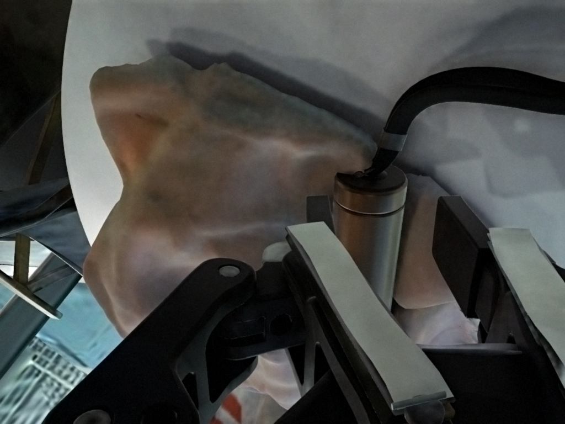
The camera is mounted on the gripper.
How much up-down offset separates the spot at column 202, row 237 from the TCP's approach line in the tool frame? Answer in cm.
1.3 cm down
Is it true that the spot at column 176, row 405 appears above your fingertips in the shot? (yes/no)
no
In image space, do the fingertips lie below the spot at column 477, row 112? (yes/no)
yes
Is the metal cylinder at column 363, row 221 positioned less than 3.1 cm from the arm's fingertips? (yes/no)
yes
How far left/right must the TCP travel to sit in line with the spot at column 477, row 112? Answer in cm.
3.0 cm to the right
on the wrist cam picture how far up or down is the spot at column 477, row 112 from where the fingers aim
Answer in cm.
3.3 cm up
